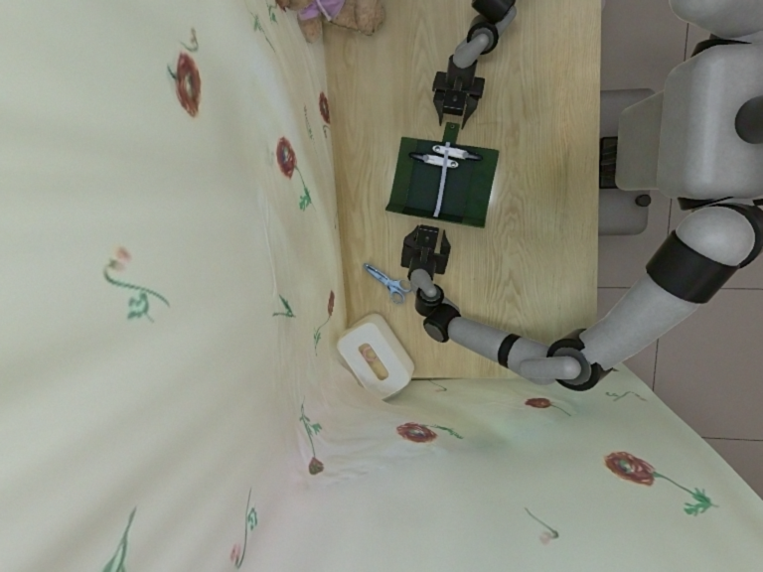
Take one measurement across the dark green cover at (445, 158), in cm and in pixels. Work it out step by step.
True size ≈ 22.2 cm
Edges: (434, 220), (453, 123)
Size in the image = √((453 - 434)² + (220 - 123)²) = 99 px
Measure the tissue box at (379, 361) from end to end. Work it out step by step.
True size ≈ 19.3 cm
Edges: (353, 323), (399, 390)
Size in the image = √((399 - 353)² + (390 - 323)²) = 81 px
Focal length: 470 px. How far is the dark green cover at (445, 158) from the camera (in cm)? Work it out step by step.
Distance from the camera = focal length × true size / size in the image = 470 × 22.2 / 99 = 105.4 cm
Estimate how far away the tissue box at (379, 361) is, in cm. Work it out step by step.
Distance from the camera = focal length × true size / size in the image = 470 × 19.3 / 81 = 112.0 cm
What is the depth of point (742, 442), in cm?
184.3
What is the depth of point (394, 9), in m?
1.045
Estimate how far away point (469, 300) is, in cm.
114.4
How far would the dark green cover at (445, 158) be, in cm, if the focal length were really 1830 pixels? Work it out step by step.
Distance from the camera = focal length × true size / size in the image = 1830 × 22.2 / 99 = 410.4 cm
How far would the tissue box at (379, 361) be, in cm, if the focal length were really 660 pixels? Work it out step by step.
Distance from the camera = focal length × true size / size in the image = 660 × 19.3 / 81 = 157.3 cm
